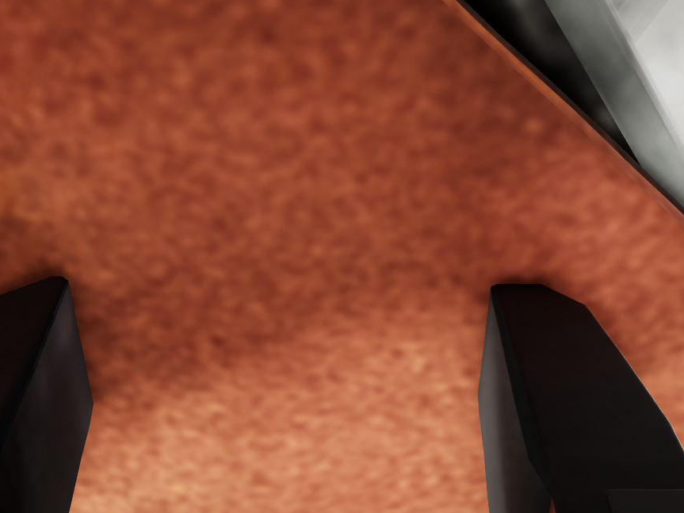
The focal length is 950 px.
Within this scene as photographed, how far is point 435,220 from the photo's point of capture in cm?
11.5

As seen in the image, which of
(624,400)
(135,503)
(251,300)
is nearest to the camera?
(624,400)

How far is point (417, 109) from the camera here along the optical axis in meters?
0.107

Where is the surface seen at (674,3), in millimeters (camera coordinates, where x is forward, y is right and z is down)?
(117, 41, -31)

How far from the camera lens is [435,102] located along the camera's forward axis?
10.7cm

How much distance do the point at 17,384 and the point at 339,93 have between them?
0.047m

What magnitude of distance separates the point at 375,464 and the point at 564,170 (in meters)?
0.055

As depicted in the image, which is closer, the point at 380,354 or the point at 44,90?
the point at 44,90

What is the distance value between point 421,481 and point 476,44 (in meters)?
0.070

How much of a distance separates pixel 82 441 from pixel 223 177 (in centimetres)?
4.2

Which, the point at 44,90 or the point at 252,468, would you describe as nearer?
the point at 44,90

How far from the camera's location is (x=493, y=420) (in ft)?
0.381

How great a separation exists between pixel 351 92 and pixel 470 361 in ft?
0.143

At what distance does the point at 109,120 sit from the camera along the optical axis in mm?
107

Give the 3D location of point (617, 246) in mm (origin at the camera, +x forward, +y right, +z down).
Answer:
(118, 34, -1)

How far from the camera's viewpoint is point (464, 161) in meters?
0.111

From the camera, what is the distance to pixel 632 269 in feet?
0.394

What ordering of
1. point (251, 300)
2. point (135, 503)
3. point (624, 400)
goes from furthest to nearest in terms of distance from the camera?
point (135, 503) → point (251, 300) → point (624, 400)

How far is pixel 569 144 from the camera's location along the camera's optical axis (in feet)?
0.361

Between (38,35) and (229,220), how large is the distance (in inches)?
1.21

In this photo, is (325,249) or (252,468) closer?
(325,249)

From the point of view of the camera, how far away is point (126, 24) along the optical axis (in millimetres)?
100

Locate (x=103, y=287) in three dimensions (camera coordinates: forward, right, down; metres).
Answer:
(0.122, -0.031, 0.004)
